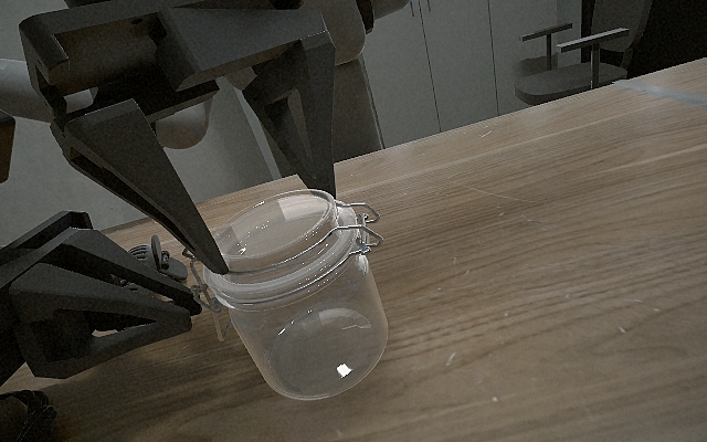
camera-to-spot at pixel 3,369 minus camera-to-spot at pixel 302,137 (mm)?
-353
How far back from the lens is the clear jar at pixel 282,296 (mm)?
158
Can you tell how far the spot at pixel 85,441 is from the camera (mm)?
212
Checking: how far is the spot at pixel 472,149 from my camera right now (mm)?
425
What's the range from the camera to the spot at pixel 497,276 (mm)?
236
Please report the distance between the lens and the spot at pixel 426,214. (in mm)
327
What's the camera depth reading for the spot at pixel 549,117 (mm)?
445
